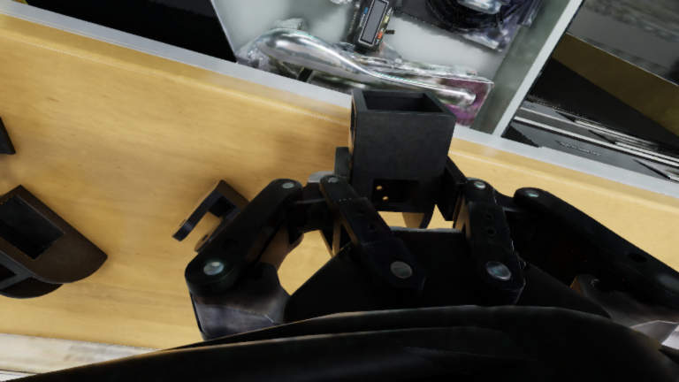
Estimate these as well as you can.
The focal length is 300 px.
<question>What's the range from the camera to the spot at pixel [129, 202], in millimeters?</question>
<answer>235mm</answer>
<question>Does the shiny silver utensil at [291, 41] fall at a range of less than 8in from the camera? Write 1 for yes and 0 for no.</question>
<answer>0</answer>
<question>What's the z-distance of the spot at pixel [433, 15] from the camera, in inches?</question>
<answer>11.7in</answer>
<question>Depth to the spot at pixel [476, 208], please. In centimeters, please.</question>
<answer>10.4cm</answer>
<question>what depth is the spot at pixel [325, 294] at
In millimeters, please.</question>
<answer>76mm</answer>
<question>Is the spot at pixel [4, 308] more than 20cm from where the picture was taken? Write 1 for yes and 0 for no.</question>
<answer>1</answer>
